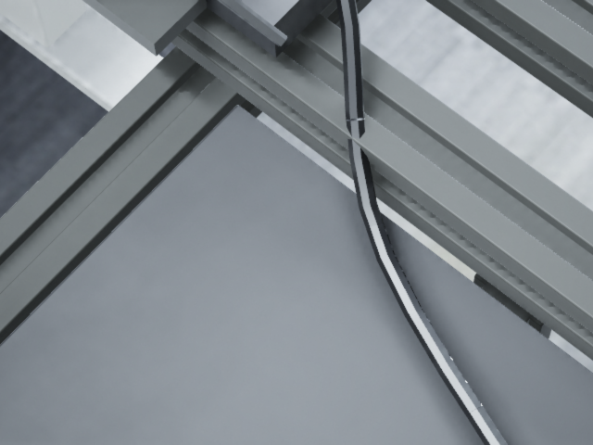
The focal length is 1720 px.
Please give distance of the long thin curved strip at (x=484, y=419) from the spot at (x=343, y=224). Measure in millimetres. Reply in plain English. Just about 83mm.
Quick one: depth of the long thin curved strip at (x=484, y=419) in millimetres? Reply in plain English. It's 537mm away.
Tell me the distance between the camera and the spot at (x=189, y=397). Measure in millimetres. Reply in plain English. I'd say 550mm.
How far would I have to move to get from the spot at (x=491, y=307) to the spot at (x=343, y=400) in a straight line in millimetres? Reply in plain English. I'd say 58mm.
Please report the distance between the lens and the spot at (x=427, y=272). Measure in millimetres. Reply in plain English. I'd say 566mm.
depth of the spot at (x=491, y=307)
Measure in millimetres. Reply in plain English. Somewhere near 560mm.
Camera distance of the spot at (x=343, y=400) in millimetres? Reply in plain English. It's roughly 548mm from the lens.
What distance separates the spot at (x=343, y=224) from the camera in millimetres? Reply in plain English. Looks like 574mm.
